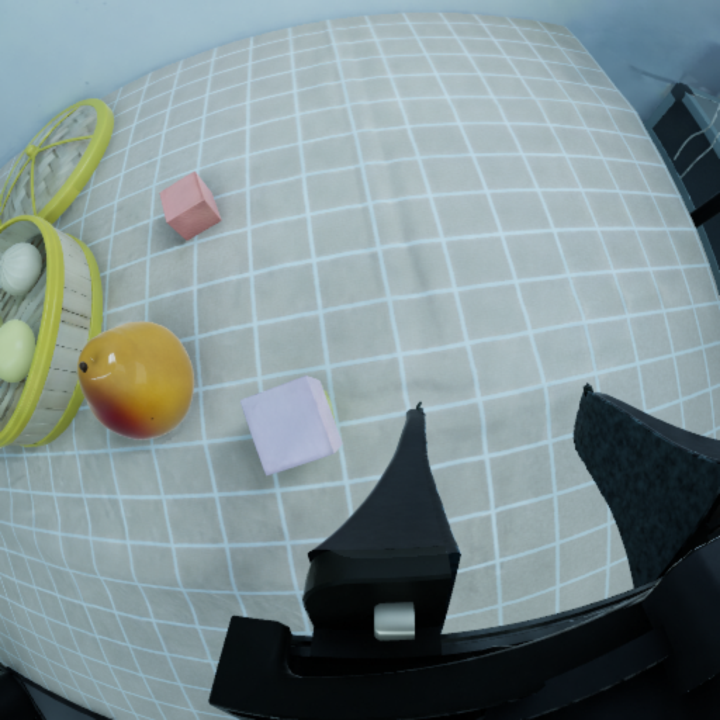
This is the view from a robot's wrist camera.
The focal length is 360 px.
1. Judge whether the pink cube seen at (x=196, y=203) lies more than 400 mm away from the camera. Yes or no?
no
2. The purple cube seen at (x=287, y=436) is how far from the camera? Give it in mm.
161
3. Is the orange fruit seen at (x=145, y=360) nearer than 400 mm to the camera or not? Yes or no?
yes
4. Compute the depth of the steamer lid seen at (x=54, y=151) in camera coordinates. Give it in mm.
259
5. Would the white bun seen at (x=18, y=280) be more than 100 mm from the camera in this shot? Yes or no?
yes
6. what depth is the spot at (x=532, y=692) at
Give it in mm.
26
7. Is the spot at (x=194, y=221) further away from the camera than the spot at (x=432, y=648)? Yes or no?
yes
8. Is the separation between the spot at (x=584, y=539) and the camera under 100 mm? Yes or no?
no
